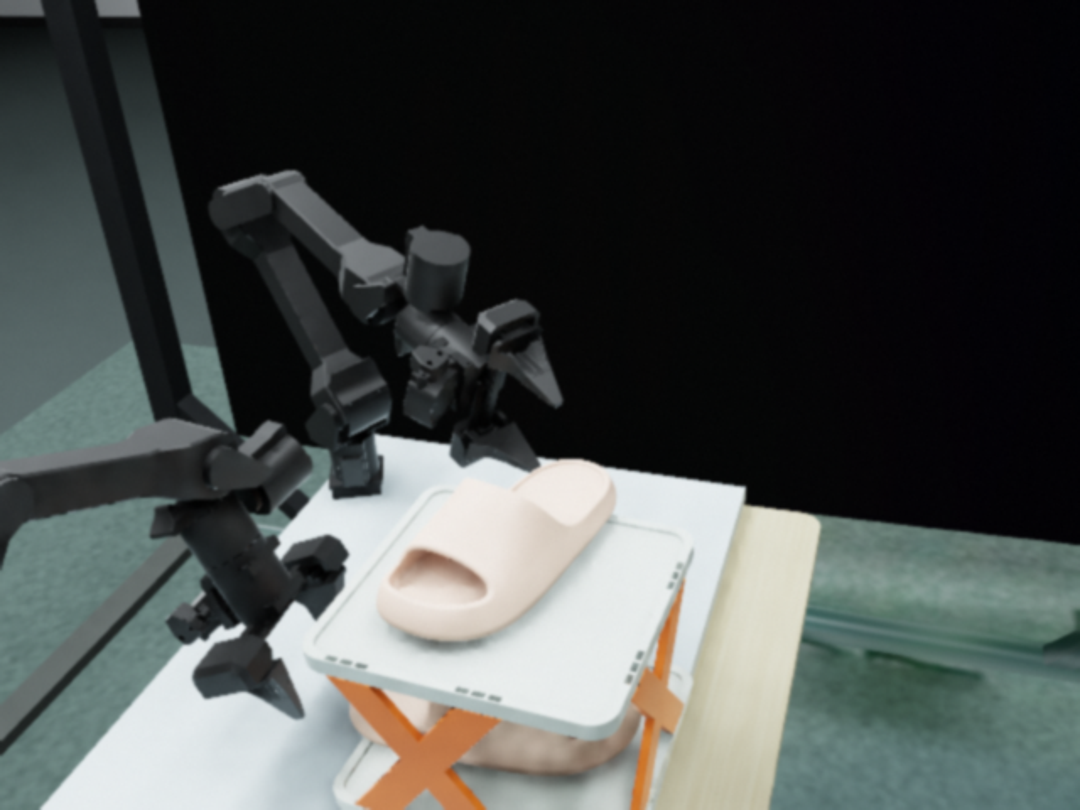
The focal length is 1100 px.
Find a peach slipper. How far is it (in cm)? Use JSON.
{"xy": [508, 562], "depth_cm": 85.7}
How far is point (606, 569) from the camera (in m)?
0.915
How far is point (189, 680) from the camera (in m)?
1.077
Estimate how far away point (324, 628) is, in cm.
87.1
